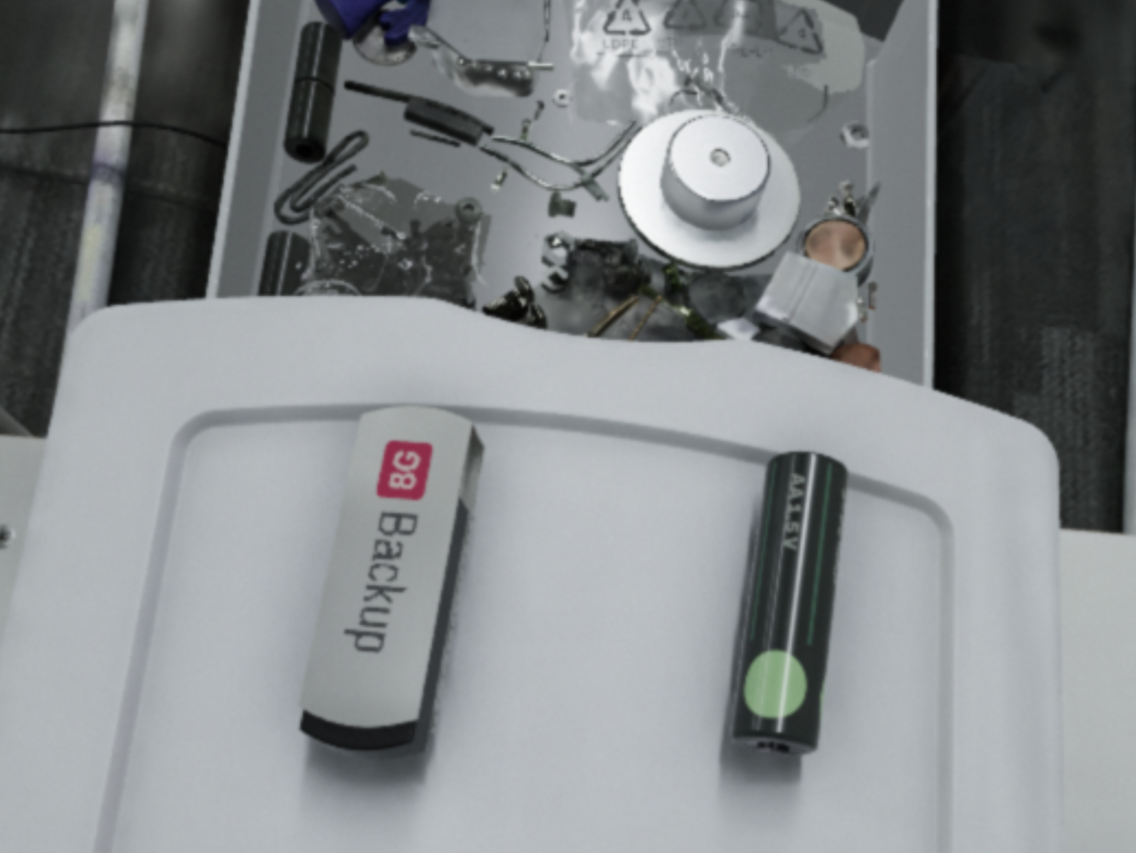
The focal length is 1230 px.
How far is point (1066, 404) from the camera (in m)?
1.33
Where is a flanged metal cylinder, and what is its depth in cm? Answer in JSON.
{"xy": [748, 198], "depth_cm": 28.8}
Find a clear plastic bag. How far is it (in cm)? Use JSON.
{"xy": [805, 82], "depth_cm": 31.7}
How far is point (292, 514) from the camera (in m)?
0.21
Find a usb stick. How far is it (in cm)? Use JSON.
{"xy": [402, 634], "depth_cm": 18.8}
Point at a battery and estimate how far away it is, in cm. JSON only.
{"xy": [794, 579], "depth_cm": 19.9}
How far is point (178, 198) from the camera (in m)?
1.27
